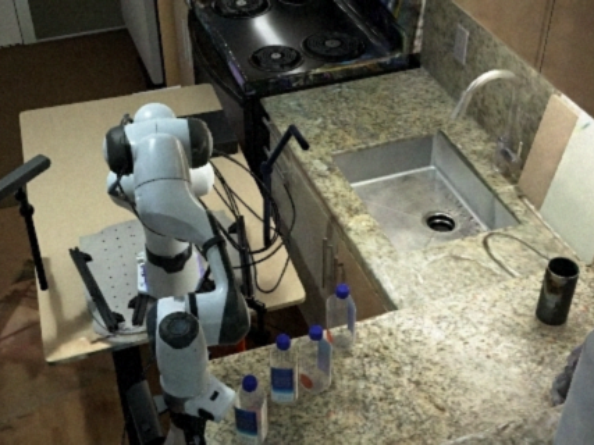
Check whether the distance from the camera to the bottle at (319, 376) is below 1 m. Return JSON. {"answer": false}
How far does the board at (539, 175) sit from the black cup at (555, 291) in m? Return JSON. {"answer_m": 0.52}
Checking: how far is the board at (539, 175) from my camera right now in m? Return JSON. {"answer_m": 2.42}
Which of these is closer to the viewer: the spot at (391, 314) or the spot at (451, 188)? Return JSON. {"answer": "spot at (391, 314)"}
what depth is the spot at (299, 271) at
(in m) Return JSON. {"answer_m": 3.04}
